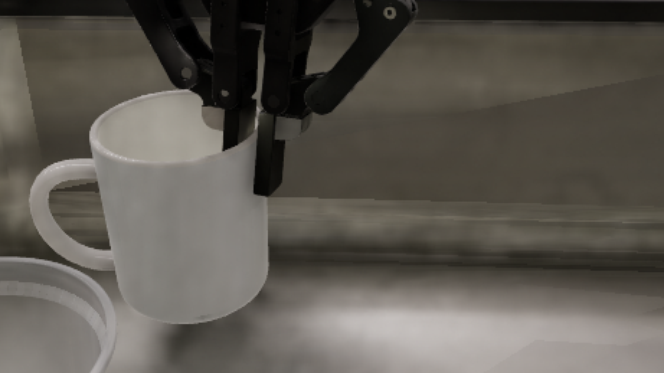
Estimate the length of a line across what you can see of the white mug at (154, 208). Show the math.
Actual size ≈ 10.3 cm
Endpoints: (33, 218), (266, 200)
Apparent size = sqrt((266 - 33)^2 + (218 - 200)^2) = 234 px
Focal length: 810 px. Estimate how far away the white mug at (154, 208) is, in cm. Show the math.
Distance = focal length * actual size / apparent size = 810 * 10.3 / 234 = 35.7 cm
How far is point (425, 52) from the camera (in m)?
0.433
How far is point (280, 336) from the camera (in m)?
0.405
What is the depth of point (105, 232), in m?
0.478
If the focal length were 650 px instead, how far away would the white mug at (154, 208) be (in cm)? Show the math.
Distance = focal length * actual size / apparent size = 650 * 10.3 / 234 = 28.6 cm
